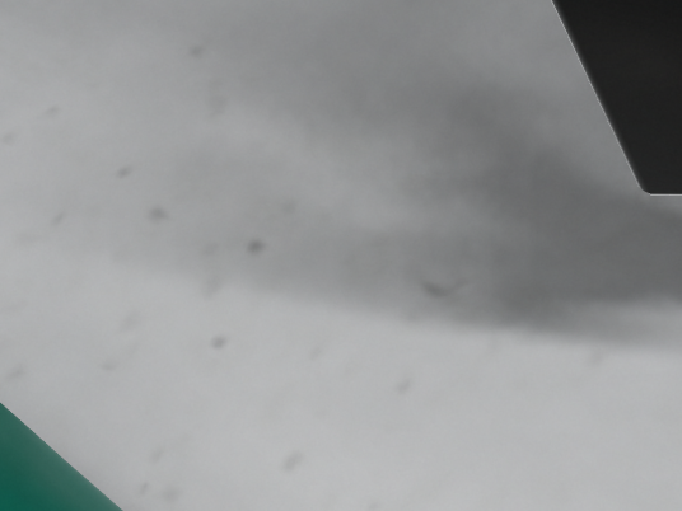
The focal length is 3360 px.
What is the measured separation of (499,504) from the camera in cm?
45.4

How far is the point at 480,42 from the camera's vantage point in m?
0.523

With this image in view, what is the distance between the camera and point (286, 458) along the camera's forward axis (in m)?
0.466

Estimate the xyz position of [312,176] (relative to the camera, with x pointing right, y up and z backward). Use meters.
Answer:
(-0.004, 0.012, -0.507)

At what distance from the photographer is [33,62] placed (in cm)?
53.5

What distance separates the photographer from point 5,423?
0.436 metres

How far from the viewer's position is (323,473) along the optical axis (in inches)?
18.22

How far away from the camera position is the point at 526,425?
46.4 cm

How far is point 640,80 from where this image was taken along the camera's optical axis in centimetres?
39.7

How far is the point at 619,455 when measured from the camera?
458mm

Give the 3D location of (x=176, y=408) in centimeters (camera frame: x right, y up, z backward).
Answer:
(-2.3, -2.2, -47.6)

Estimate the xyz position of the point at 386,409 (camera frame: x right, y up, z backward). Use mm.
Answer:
(6, -22, -470)
